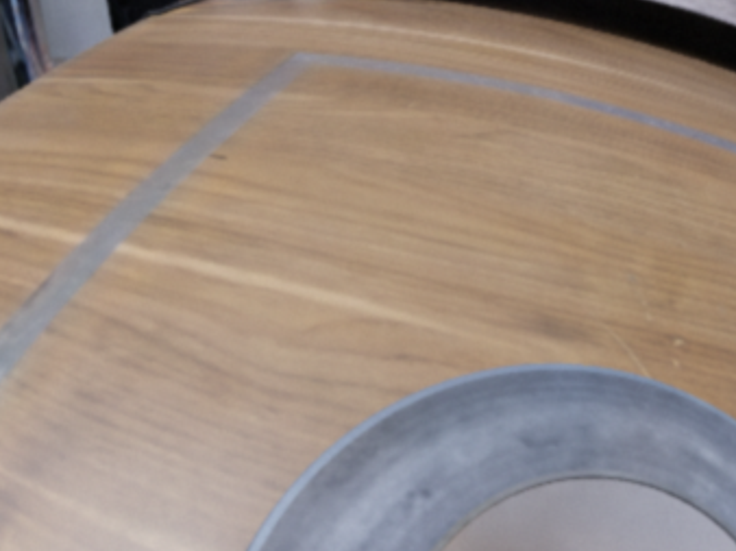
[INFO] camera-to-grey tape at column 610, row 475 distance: 10.0 cm.
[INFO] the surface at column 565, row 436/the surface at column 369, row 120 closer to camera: The surface at column 565, row 436.
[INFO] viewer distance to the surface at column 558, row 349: 19.2 cm.
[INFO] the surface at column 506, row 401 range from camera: 11.3 cm.
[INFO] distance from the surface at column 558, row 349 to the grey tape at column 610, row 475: 9.6 cm.
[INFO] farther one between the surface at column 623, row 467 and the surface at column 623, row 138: The surface at column 623, row 138.
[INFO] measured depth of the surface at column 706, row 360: 19.1 cm.
